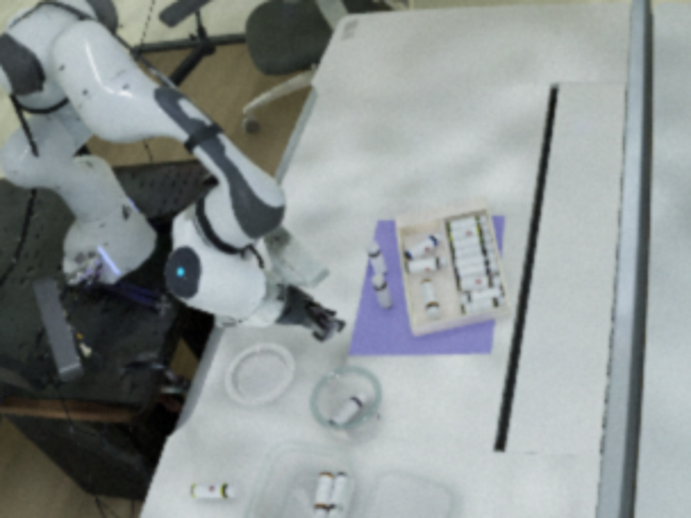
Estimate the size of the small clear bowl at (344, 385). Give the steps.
Actual span: about 12.8 cm
Edges: (346, 365), (346, 442)
Span in the image = 442 - 365 = 77 px
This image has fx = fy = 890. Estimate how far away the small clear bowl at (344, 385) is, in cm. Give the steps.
Distance = focal length * actual span / span in the image = 890 * 12.8 / 77 = 147.9 cm
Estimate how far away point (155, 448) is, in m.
2.099
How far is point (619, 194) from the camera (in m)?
1.702
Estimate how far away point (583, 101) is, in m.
1.890
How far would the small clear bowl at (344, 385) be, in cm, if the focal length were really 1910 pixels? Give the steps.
Distance = focal length * actual span / span in the image = 1910 * 12.8 / 77 = 317.5 cm
